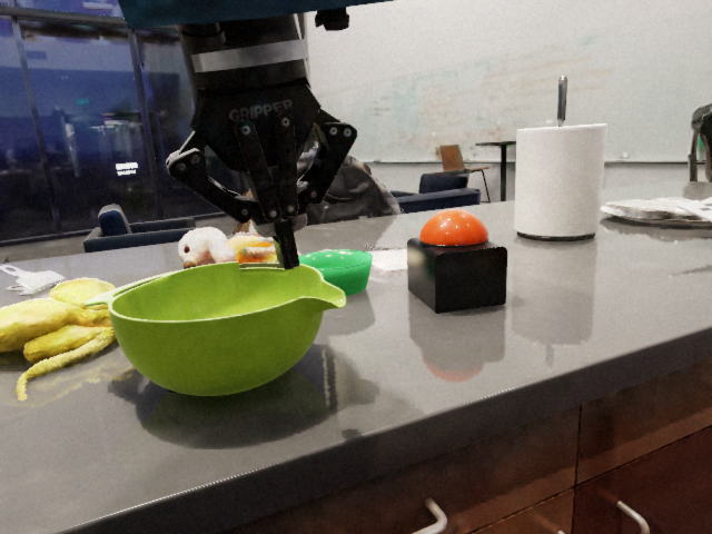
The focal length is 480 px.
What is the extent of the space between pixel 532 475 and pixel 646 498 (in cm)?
20.6

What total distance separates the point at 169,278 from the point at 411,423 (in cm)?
28.9

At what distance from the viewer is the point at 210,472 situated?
1.054 ft

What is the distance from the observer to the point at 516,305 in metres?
0.604

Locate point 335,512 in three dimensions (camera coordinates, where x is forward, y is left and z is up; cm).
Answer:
(38.0, 1.6, -19.6)

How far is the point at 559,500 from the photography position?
19.50 inches

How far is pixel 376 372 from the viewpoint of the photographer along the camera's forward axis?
449mm

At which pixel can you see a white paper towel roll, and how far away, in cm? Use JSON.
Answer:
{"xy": [545, 181], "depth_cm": 91.8}

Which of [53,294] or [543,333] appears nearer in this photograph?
[543,333]

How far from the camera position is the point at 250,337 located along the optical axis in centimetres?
36.0

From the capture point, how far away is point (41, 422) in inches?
15.56

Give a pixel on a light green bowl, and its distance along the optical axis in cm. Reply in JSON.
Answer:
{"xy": [184, 345], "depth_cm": 35.1}

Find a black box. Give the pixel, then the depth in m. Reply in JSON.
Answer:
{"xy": [475, 274], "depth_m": 0.586}

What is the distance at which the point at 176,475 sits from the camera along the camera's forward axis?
320 mm

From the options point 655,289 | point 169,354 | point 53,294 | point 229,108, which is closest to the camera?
point 229,108

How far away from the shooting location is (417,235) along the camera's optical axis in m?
1.091

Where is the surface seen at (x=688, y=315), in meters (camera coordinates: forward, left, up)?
(0.540, -0.377, -0.055)

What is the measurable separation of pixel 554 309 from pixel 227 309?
0.388 metres

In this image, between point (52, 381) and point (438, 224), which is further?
point (438, 224)

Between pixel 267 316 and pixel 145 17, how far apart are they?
0.225 metres
